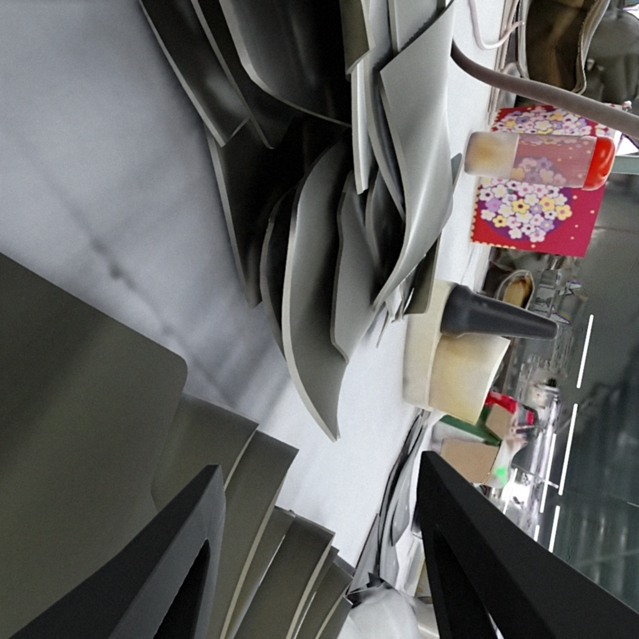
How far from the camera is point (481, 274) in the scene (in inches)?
49.96

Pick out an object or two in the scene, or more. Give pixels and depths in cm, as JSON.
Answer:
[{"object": "dark grey tapered cylinder", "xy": [528, 324], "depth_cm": 52.9}]

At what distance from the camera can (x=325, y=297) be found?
21.1 cm

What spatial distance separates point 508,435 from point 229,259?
40.44 inches

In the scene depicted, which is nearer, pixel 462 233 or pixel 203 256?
pixel 203 256

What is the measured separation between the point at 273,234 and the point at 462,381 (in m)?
0.459

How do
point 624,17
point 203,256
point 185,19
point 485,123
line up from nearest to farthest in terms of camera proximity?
point 185,19 < point 203,256 < point 485,123 < point 624,17

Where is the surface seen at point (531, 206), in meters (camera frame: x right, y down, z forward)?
(0.381, -0.204, 0.790)

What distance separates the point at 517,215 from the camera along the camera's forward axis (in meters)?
0.814

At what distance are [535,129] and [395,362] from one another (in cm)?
53.1

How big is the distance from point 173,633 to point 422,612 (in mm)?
1321

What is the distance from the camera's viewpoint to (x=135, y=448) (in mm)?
145

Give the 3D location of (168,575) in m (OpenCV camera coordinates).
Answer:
(-0.023, 0.038, 0.066)

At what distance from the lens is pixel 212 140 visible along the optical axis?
6.31 inches

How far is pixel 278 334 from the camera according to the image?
0.205m

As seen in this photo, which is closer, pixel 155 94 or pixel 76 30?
pixel 76 30

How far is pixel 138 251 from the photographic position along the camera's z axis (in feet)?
0.497

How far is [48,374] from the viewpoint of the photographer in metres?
0.118
